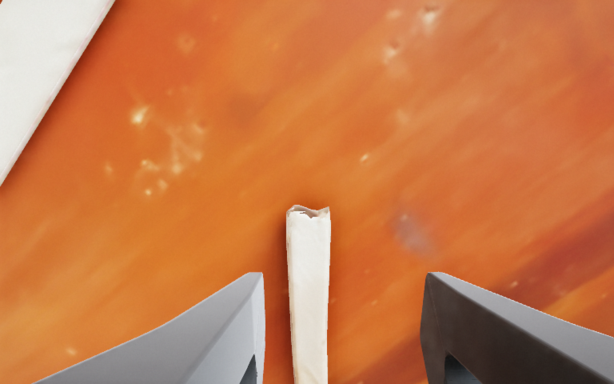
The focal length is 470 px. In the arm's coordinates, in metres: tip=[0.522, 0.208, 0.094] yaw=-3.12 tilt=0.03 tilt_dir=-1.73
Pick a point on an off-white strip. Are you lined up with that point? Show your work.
Off-white strip: at (303, 270)
Where the gripper would land: (334, 236)
Error right in the picture ≈ -0.007 m
Error up in the picture ≈ -0.006 m
Picture right, in the arm's axes = (cos(yaw), sin(yaw)) = (cos(-3.12), sin(-3.12)) = (-1.000, -0.022)
Picture up, in the arm's axes = (-sin(yaw), cos(yaw)) = (0.022, -1.000)
Move = error right × picture right + error up × picture up = -0.007 × (-1.000, -0.022) + (-0.006) × (0.022, -1.000) = (0.007, 0.006) m
Target = tip + move = (0.522, 0.208) + (0.007, 0.006) = (0.529, 0.214) m
Length of the move = √(0.007² + 0.006²) = 0.009 m
Lined up (within 0.02 m)? 0.009 < 0.02, so yes
